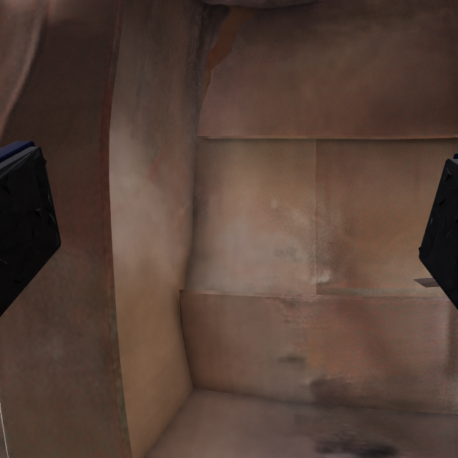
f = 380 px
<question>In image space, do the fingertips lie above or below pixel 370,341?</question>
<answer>above</answer>
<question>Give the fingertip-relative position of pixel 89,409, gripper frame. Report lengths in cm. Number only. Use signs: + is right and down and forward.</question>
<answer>-6.4, 11.1, 2.8</answer>
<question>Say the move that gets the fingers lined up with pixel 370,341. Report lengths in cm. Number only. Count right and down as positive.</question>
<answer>11.9, 21.5</answer>
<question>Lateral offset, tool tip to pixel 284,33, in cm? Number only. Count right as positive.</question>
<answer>4.3</answer>
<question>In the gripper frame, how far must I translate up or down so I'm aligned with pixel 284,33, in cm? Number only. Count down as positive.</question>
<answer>-3.2</answer>
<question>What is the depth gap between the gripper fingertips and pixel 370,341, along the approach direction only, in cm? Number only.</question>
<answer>18.5</answer>
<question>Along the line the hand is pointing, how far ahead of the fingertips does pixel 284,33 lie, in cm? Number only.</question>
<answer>38.7</answer>
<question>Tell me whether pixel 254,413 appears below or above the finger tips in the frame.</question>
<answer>below</answer>
